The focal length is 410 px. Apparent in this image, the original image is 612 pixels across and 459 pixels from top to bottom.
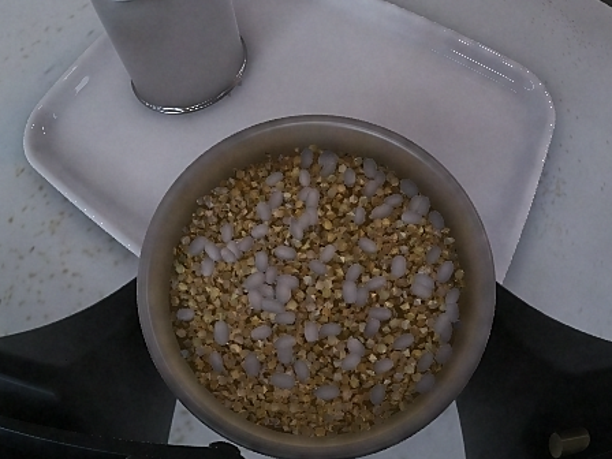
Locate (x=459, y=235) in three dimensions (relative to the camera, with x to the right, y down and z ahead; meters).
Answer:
(0.032, 0.002, 0.082)

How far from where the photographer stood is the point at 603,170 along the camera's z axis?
19.3 centimetres

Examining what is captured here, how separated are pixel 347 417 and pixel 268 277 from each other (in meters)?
0.031

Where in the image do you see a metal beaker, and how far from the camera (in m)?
[176,15], 0.145 m

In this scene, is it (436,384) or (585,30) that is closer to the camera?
(436,384)

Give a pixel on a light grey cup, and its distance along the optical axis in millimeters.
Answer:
(178, 200), 80 millimeters

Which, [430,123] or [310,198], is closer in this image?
[310,198]

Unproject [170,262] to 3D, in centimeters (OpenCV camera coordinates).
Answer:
(-2.9, 0.8, 8.5)

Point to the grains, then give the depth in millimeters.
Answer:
[342, 335], 81 millimeters

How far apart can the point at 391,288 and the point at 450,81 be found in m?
0.167

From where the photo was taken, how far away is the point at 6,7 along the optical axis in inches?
9.82

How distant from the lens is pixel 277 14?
0.740 feet

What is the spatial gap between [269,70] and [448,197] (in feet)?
0.531

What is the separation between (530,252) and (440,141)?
7.2cm

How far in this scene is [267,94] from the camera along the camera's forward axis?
207 millimetres

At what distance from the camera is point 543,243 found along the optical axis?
0.182m

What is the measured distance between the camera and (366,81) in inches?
8.21

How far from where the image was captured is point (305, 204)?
3.50 inches

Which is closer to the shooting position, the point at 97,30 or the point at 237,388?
the point at 237,388

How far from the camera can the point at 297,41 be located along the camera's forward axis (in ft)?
0.716
